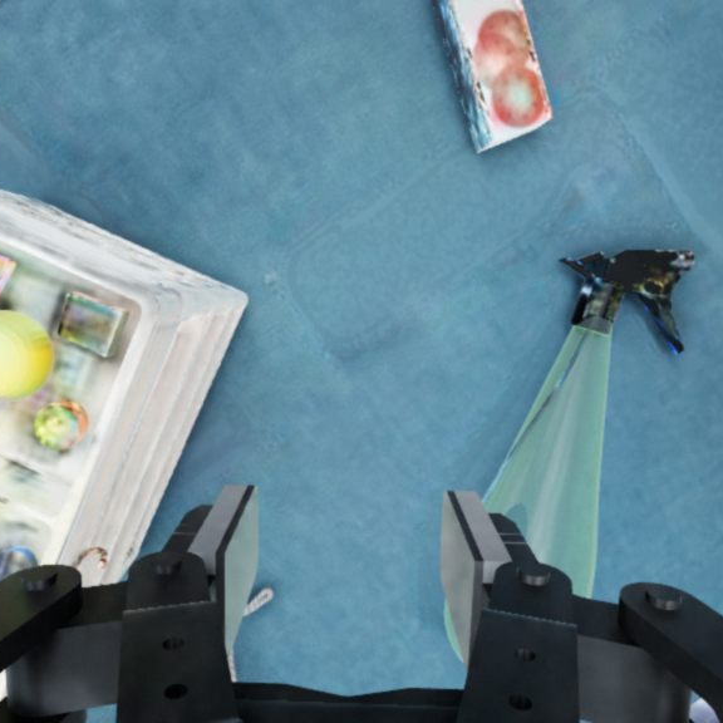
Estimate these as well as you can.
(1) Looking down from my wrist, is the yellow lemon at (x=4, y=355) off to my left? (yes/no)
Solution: yes
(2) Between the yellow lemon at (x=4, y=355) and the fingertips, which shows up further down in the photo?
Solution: the fingertips
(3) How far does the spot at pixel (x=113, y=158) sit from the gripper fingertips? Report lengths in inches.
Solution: 15.6 in
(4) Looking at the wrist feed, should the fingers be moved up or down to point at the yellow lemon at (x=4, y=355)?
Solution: up
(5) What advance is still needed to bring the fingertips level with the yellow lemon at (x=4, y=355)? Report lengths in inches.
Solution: 3.6 in
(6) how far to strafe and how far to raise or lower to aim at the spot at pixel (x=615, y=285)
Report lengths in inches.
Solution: right by 6.9 in, up by 1.3 in
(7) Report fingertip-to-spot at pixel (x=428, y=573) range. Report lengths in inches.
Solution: 15.1 in
